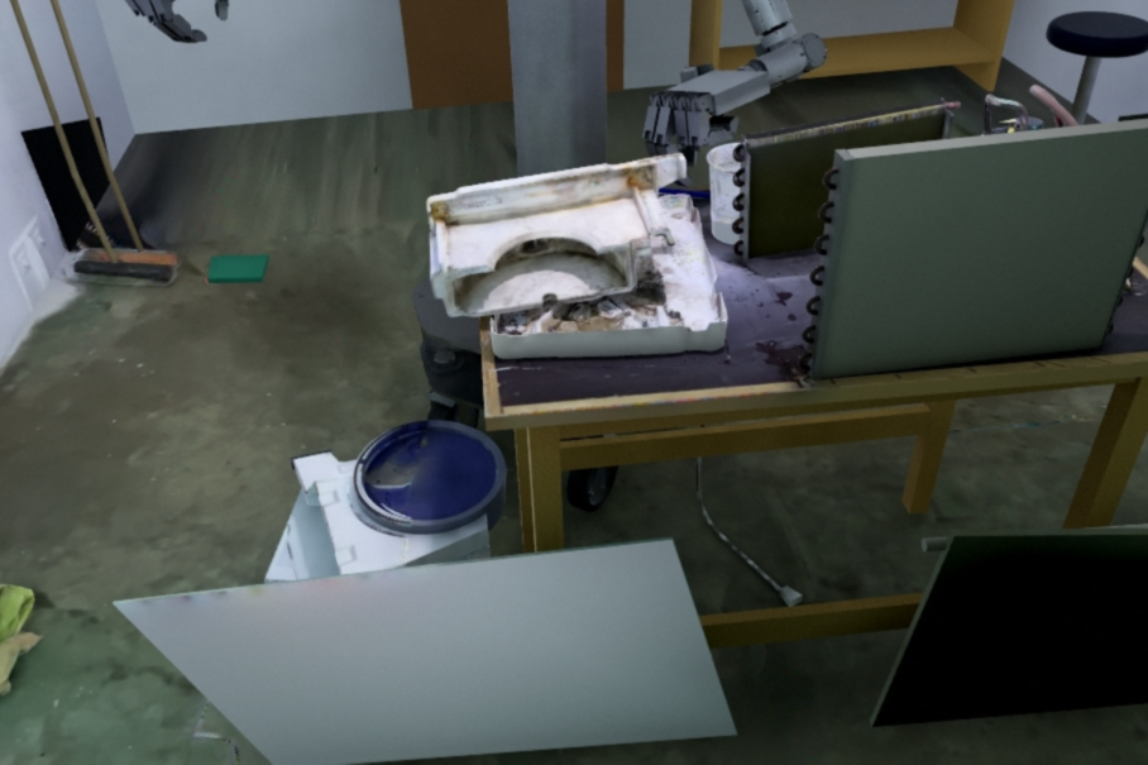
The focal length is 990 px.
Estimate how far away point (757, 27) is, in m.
1.71
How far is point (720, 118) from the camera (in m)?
1.58
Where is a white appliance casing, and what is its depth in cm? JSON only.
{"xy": [372, 549], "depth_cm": 152.4}
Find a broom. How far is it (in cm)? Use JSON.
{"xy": [157, 276], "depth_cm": 308.7}
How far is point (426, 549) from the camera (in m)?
1.52
